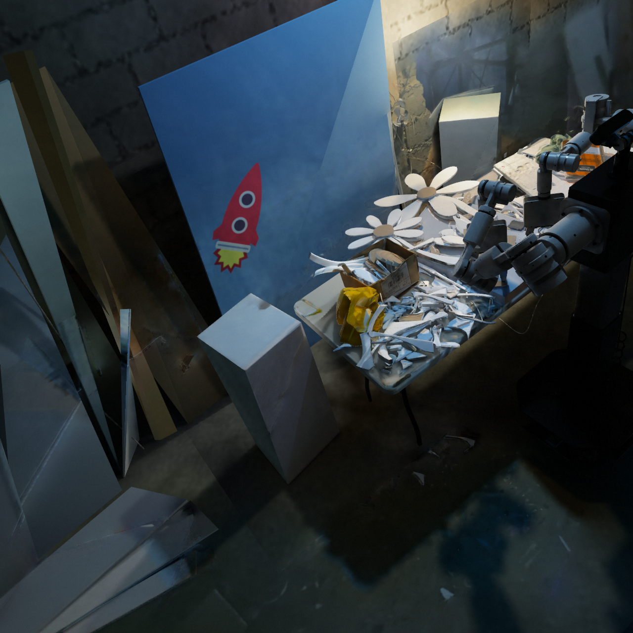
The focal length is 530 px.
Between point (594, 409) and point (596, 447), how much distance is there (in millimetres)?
192

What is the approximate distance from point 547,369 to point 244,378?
1485 millimetres

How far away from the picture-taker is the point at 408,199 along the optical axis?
2.94 meters

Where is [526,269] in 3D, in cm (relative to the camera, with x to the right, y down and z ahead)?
(63.7, -14.3, 159.3)

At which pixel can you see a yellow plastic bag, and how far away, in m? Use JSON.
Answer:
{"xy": [354, 323], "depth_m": 2.223}

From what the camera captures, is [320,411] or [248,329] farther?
[320,411]

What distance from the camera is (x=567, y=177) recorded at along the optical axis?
2.68 meters

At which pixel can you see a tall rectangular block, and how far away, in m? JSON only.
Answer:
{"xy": [269, 405], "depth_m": 2.377}

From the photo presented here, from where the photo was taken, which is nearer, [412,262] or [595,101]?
[595,101]

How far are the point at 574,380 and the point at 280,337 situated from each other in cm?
131.3

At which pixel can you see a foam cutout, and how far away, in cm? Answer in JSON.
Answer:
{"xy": [411, 181], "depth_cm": 306.3}

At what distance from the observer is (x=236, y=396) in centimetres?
258.8

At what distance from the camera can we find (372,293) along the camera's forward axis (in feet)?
7.43

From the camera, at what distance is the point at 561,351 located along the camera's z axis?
2650mm

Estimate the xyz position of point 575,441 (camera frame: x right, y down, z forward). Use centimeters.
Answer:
(112.9, 54.5, 229.0)

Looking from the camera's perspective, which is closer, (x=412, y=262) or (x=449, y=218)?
(x=412, y=262)

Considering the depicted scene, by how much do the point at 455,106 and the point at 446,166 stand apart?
386 millimetres

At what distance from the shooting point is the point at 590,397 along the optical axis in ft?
7.60

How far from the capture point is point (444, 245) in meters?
2.55

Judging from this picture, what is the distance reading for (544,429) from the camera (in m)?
2.50
